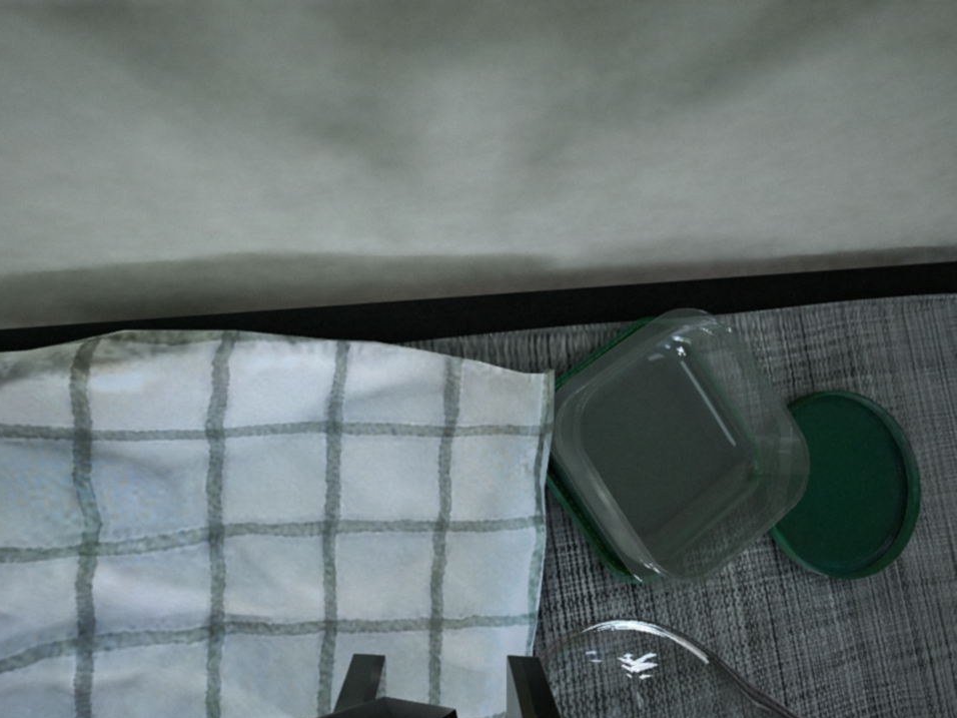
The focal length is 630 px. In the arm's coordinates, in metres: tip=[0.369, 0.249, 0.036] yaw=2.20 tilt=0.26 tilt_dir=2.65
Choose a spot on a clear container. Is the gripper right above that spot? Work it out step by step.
Clear container: at (621, 432)
Spot straight below the gripper: (387, 606)
Offset right in the image ≈ 0.098 m
Offset up in the image ≈ 0.065 m
Image right, in the arm's axes = (cos(yaw), sin(yaw)) = (cos(2.20), sin(2.20)) = (-0.589, 0.808)
Image up, in the arm's axes = (-sin(yaw), cos(yaw)) = (-0.808, -0.589)
Move = offset right × image right + offset up × image up = 0.098 × (-0.589, 0.808) + 0.065 × (-0.808, -0.589) = (-0.110, 0.041) m
Goal = tip + move = (0.369, 0.249) + (-0.110, 0.041) = (0.259, 0.290) m
Distance to move = √((-0.110)² + 0.041²) = 0.117 m
Lined up (within 0.02 m)? 0.117 ≥ 0.02, so no
